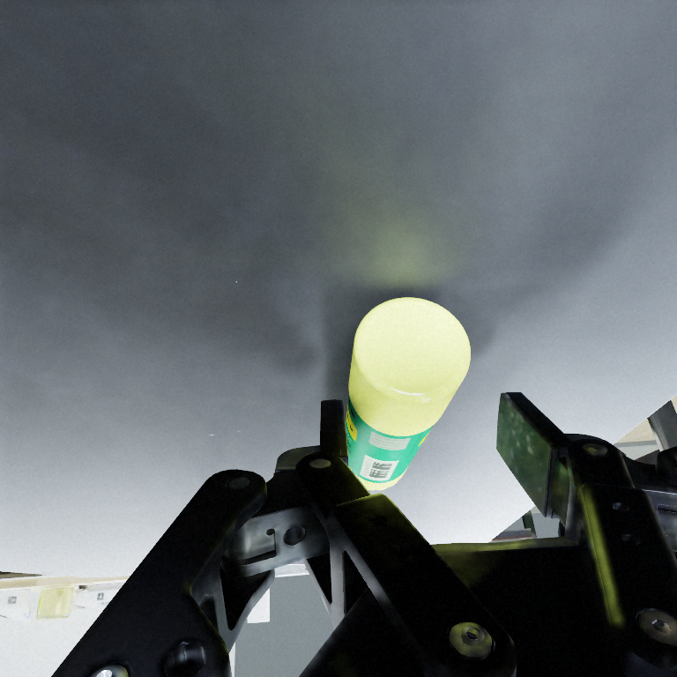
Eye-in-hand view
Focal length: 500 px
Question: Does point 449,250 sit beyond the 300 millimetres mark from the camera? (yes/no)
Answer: no

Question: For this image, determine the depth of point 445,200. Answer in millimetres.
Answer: approx. 106 millimetres

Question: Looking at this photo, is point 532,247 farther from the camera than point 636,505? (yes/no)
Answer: yes

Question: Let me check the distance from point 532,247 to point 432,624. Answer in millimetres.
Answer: approx. 89 millimetres

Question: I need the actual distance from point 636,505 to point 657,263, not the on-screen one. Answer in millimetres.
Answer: approx. 72 millimetres

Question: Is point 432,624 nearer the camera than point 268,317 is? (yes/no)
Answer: yes

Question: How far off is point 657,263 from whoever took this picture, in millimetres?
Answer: approx. 133 millimetres

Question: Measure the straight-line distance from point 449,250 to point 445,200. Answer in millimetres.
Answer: approx. 18 millimetres

